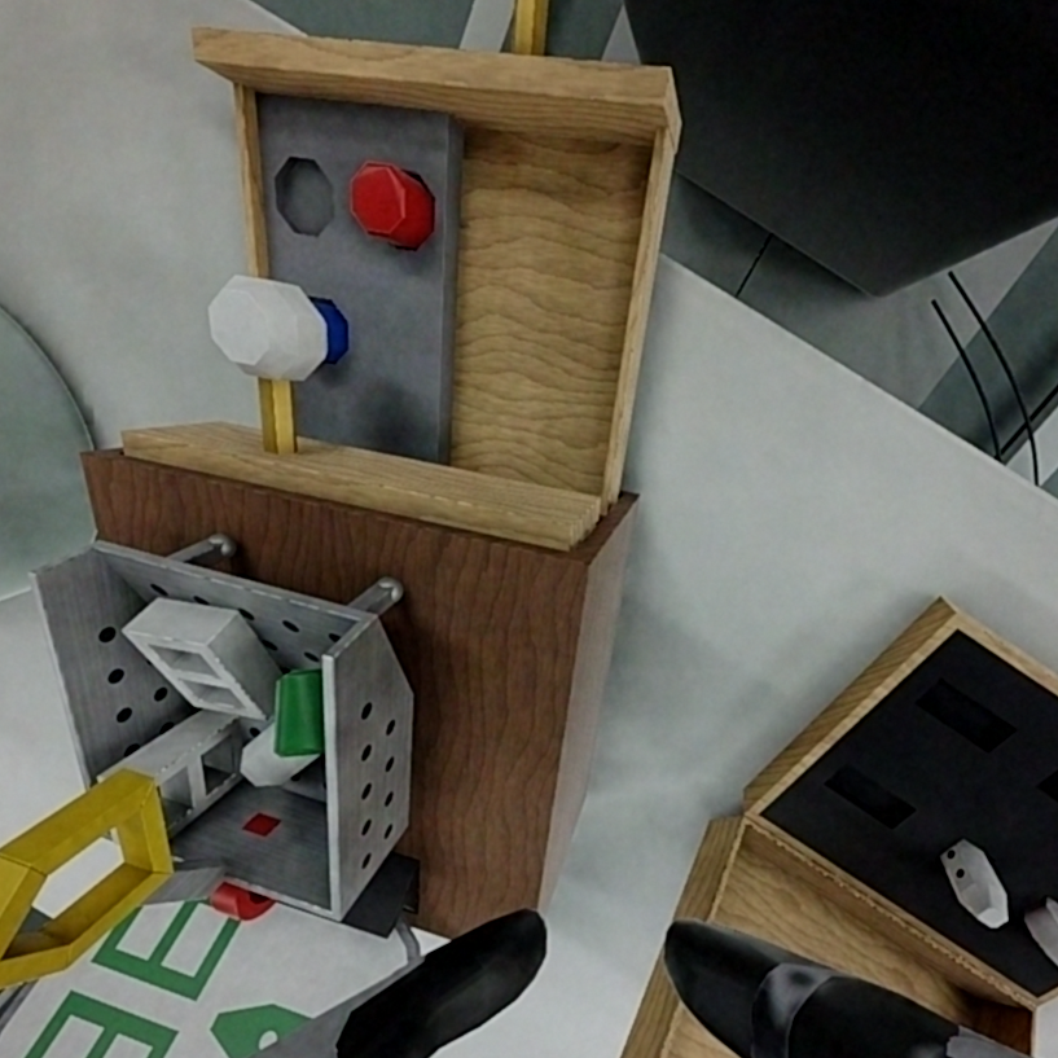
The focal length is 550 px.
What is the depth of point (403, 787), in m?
0.15
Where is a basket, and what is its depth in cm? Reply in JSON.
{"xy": [255, 828], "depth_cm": 15.2}
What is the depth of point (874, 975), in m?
0.25
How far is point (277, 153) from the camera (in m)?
0.17
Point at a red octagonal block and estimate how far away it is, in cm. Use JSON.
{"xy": [398, 197], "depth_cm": 15.6}
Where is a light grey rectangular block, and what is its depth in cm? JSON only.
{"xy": [210, 646], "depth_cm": 12.3}
